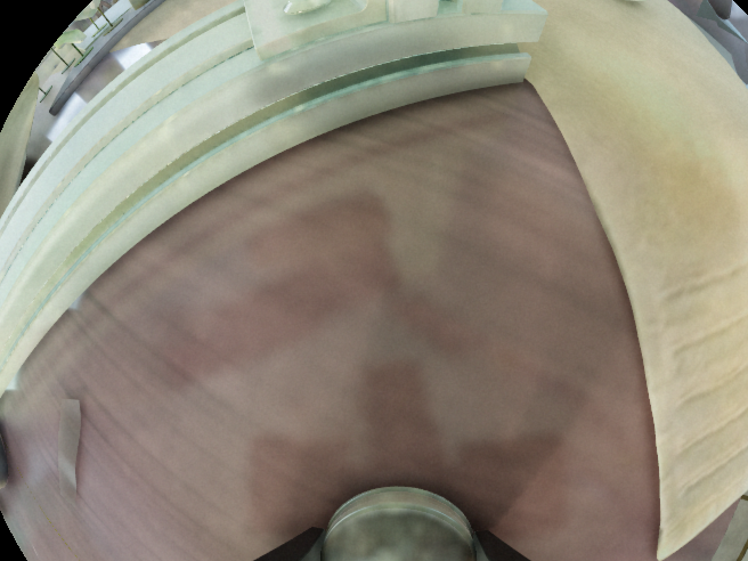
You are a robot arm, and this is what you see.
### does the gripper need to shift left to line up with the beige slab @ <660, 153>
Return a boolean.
false

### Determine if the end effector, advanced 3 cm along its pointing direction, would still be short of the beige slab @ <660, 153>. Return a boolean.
true

